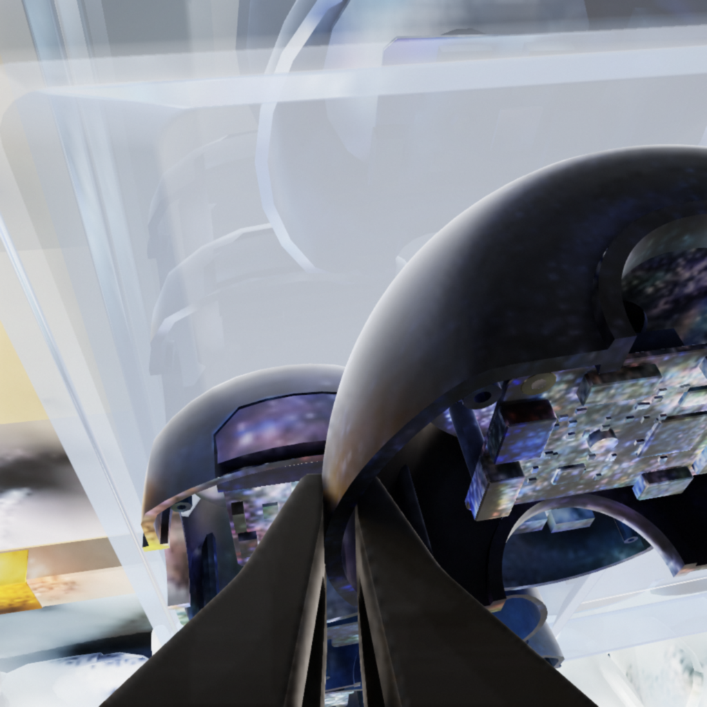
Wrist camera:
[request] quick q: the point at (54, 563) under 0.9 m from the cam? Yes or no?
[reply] Yes.
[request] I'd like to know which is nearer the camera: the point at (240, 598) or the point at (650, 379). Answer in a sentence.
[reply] The point at (240, 598) is closer.
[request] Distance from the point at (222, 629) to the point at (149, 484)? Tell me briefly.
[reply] Close to 0.11 m.
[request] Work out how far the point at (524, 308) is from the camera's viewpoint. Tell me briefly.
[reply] 0.08 m, roughly.
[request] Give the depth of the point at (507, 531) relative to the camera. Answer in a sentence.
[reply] It's roughly 0.14 m from the lens.
